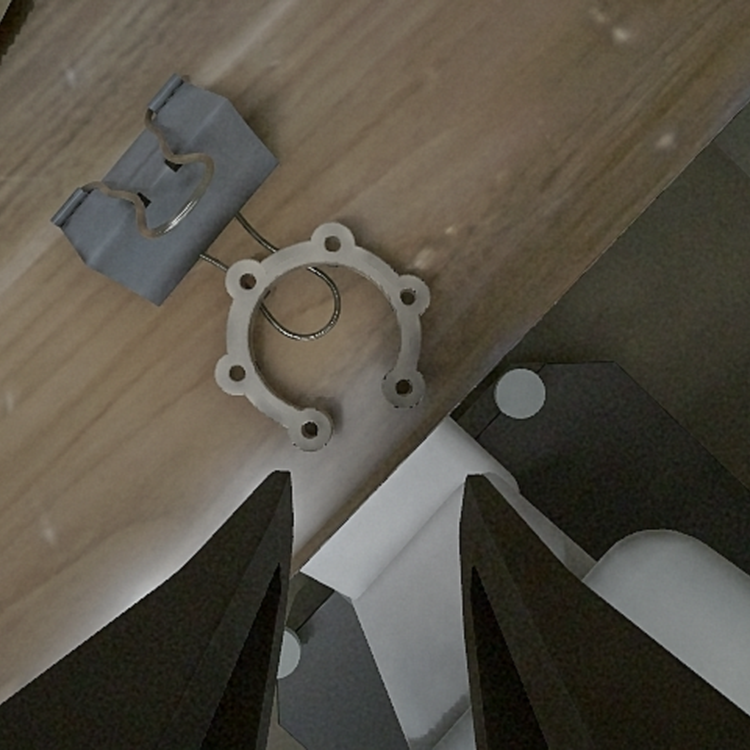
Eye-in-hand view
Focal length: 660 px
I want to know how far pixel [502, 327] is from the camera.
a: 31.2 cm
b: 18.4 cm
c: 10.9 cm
b
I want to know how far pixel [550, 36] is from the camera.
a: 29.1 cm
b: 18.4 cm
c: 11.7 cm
b
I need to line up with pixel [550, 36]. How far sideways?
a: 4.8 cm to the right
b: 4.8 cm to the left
a
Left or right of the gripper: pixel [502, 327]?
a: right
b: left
a
